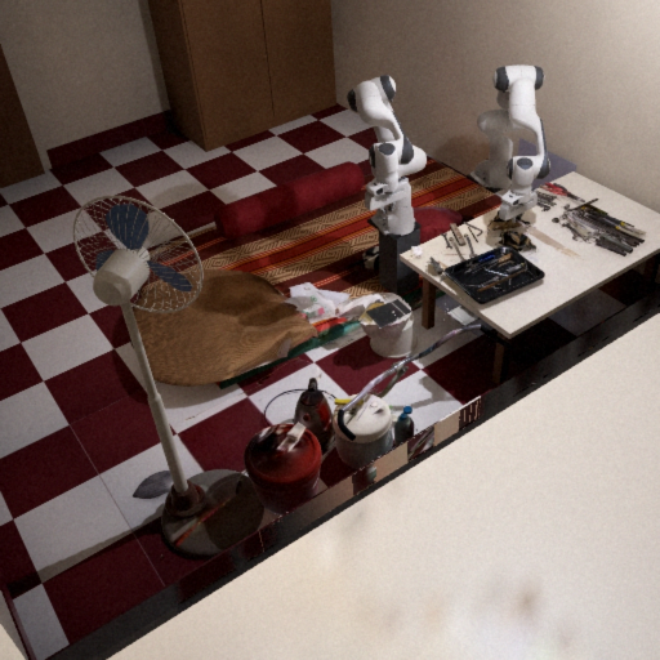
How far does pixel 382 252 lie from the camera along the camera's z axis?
3.686 metres

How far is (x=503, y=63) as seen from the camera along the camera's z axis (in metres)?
4.031

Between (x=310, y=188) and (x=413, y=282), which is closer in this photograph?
(x=413, y=282)

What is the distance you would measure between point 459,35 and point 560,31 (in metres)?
0.722

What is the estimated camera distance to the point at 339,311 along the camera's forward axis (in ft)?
11.433

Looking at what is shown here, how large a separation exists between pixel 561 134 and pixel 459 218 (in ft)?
2.174

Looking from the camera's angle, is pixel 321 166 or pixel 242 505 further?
pixel 321 166

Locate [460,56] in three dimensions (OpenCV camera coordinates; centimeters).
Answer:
(73.8, -154.4, 427.5)

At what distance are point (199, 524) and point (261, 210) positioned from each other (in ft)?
6.262

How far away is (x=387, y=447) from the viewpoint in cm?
298.3

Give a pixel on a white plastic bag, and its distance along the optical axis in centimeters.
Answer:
(302, 300), 368.7 centimeters

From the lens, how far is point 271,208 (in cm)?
416.8

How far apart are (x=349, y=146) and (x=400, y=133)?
200.7cm

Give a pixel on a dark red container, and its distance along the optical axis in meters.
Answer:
(282, 473), 2.735 meters

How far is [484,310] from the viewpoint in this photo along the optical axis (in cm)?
311.5

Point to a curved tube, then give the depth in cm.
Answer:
(344, 409), 282.6 cm

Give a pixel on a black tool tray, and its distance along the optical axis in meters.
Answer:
(460,279), 3.258 meters

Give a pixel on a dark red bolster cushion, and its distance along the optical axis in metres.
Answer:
[237,215], 4.097 metres

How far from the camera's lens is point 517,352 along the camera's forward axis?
11.398ft

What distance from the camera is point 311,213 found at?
172.20 inches

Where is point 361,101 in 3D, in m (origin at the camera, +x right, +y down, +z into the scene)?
(0.131, -0.951, 3.151)

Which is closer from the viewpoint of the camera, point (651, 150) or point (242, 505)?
point (242, 505)
